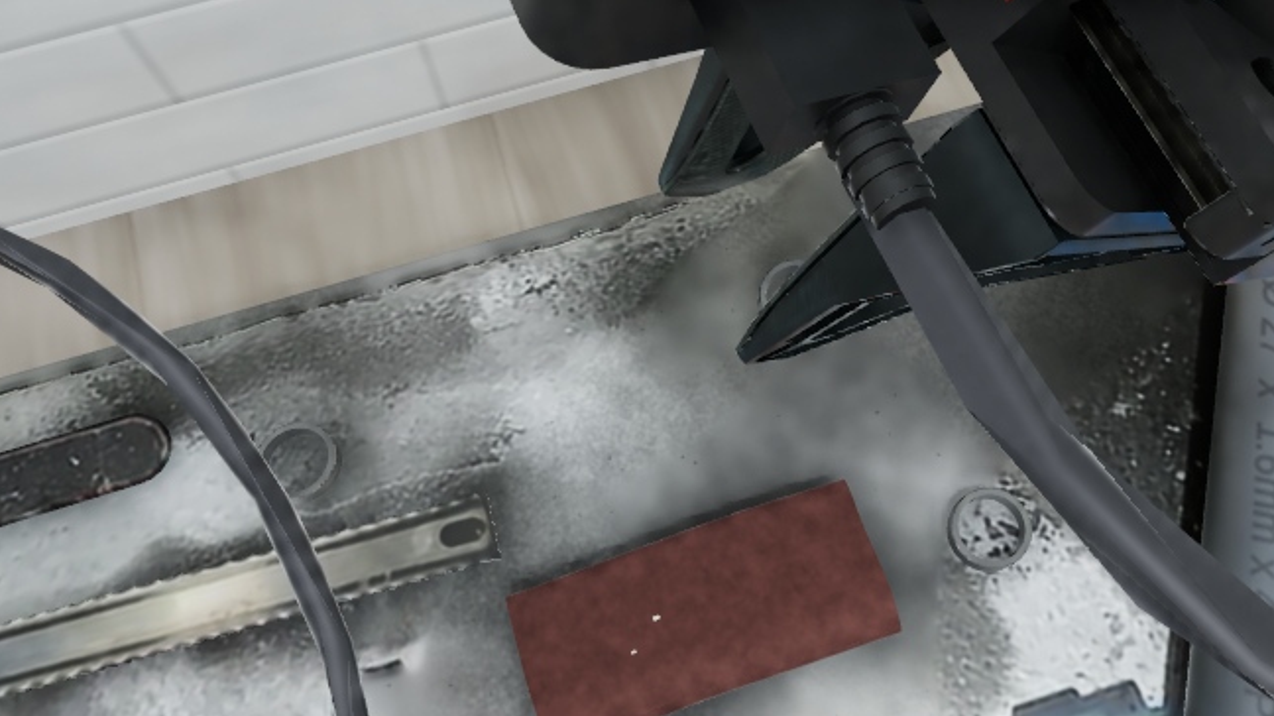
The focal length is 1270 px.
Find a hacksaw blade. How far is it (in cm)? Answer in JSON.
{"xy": [54, 634], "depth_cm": 33.4}
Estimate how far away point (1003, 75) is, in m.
0.16
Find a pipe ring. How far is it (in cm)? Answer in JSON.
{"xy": [997, 492], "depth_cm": 34.9}
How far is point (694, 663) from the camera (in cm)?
31.9
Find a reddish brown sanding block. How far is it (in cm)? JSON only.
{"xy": [744, 577], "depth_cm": 32.7}
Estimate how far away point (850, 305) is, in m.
0.20
